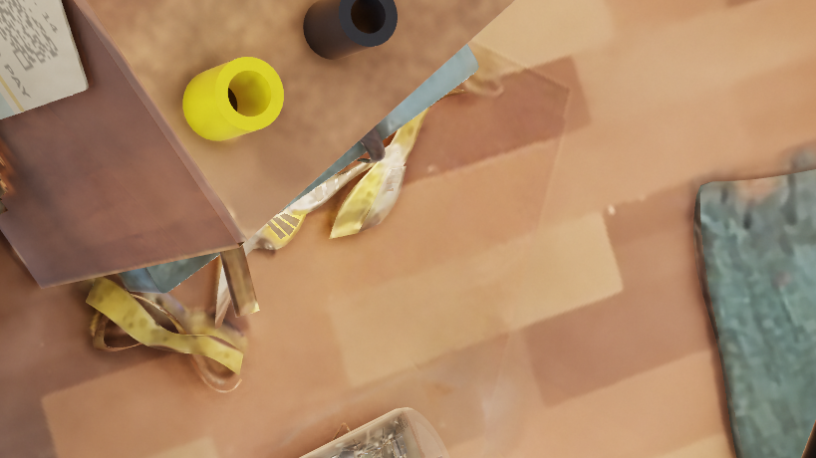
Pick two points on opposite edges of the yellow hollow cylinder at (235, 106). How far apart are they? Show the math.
Real size ≈ 3.7 cm
Endpoints: (219, 65), (246, 133)
Apparent size = sqrt((246 - 219)^2 + (133 - 65)^2) = 73 px
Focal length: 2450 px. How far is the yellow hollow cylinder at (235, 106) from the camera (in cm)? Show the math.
Distance = focal length * real size / apparent size = 2450 * 3.7 / 73 = 124.2 cm
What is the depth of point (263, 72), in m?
1.25
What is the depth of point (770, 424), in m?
1.82
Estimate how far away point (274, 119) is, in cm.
125.4
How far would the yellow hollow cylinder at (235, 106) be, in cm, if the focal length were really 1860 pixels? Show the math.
Distance = focal length * real size / apparent size = 1860 * 3.7 / 73 = 94.3 cm
